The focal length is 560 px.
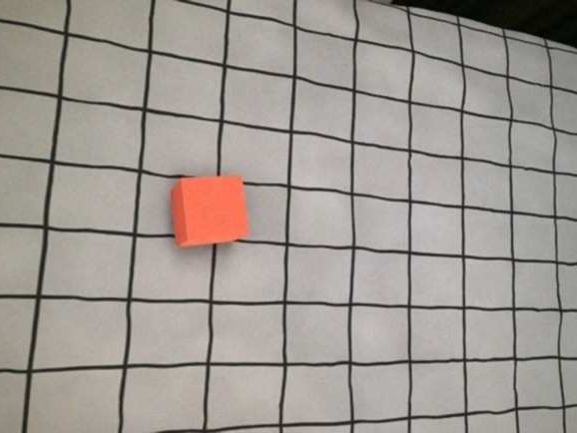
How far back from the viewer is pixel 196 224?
0.318 meters

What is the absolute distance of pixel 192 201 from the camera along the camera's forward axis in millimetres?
319

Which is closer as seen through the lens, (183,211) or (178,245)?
(183,211)

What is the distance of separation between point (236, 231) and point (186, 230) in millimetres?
28

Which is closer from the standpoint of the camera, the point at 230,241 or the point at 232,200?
the point at 232,200

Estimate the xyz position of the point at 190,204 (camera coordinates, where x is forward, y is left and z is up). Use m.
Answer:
(0.318, 0.054, 0.006)

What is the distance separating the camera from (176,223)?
340 millimetres

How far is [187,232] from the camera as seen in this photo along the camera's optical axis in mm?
315

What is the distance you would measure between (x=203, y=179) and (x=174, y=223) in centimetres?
4.0

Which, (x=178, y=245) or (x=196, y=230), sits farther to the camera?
(x=178, y=245)

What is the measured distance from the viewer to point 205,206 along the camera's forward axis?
0.321m

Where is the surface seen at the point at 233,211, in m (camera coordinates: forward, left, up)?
(0.326, 0.031, 0.003)

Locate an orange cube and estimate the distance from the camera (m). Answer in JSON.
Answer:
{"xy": [201, 212], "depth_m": 0.320}

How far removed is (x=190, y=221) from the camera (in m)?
0.317

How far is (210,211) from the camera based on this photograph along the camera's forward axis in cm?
32.1

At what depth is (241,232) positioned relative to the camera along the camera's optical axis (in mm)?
326
